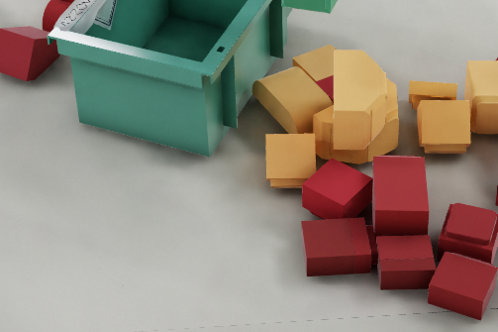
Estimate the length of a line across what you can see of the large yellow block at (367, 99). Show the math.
True size ≈ 3.4 cm
Edges: (333, 99), (386, 99)
Size in pixels = 386 - 333 = 53 px
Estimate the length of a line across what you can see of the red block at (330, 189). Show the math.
True size ≈ 4.0 cm
Edges: (307, 178), (365, 207)
Size in pixels = √((365 - 307)² + (207 - 178)²) = 65 px
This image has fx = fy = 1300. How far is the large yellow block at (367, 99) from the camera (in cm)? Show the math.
Depth = focal length × true size / size in pixels = 1300 × 3.4 / 53 = 83.4 cm
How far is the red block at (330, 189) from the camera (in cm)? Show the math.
Depth = focal length × true size / size in pixels = 1300 × 4.0 / 65 = 80.0 cm
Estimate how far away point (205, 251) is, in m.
0.80
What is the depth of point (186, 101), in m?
0.84
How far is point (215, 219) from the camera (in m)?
0.82
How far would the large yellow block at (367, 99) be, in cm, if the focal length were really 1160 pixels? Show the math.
Depth = focal length × true size / size in pixels = 1160 × 3.4 / 53 = 74.4 cm
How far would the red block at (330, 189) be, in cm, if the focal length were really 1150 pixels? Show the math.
Depth = focal length × true size / size in pixels = 1150 × 4.0 / 65 = 70.8 cm
